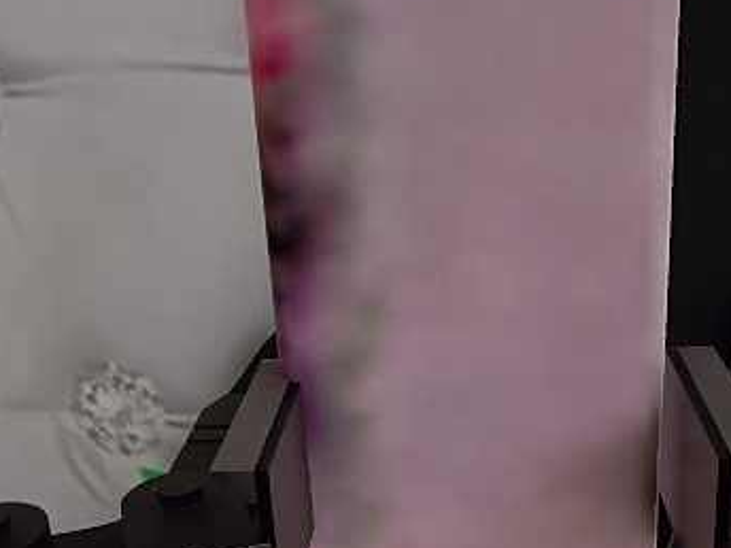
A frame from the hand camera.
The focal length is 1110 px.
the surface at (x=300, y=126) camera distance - 5 inches
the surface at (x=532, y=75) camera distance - 5 inches
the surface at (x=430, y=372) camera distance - 6 inches
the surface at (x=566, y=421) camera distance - 5 inches
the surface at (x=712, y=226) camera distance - 11 inches
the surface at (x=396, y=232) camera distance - 5 inches
